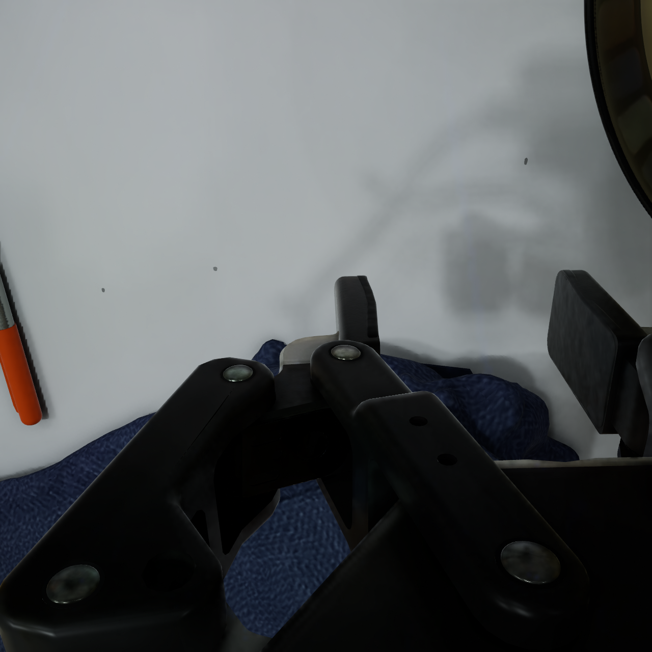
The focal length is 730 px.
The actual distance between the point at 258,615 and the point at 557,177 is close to 26.4 cm.
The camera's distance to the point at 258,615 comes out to 38.2 cm.
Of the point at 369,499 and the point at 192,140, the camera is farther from the point at 192,140.
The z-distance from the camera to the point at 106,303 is 39.7 cm.
